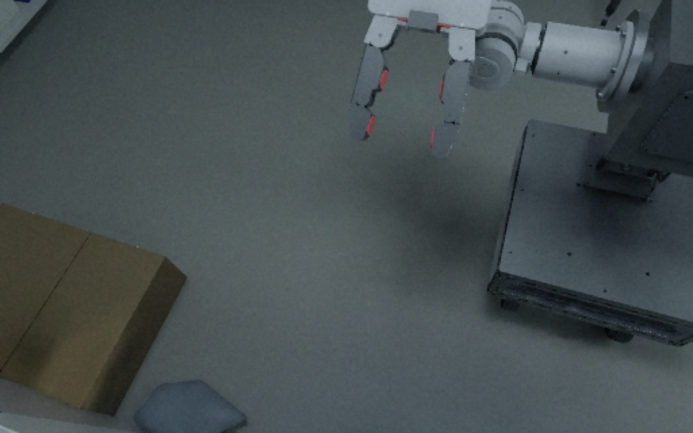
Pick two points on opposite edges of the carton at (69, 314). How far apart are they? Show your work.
True size ~ 51.6 cm
Opposite edges: (44, 393), (96, 234)
Apparent size = sqrt((96 - 44)**2 + (393 - 234)**2) = 167 px
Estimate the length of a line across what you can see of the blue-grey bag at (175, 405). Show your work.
True size ~ 29.4 cm
Opposite edges: (139, 405), (234, 405)
Apparent size = 234 - 139 = 95 px
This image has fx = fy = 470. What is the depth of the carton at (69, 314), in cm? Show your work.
Depth = focal length * true size / apparent size = 470 * 51.6 / 167 = 145.2 cm
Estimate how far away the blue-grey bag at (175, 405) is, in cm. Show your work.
Depth = focal length * true size / apparent size = 470 * 29.4 / 95 = 145.5 cm
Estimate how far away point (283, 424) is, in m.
1.478
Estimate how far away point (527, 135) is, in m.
1.410
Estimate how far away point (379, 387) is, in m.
1.504
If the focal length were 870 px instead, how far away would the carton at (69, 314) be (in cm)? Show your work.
Depth = focal length * true size / apparent size = 870 * 51.6 / 167 = 268.8 cm
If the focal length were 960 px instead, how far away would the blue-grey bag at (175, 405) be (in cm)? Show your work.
Depth = focal length * true size / apparent size = 960 * 29.4 / 95 = 297.1 cm
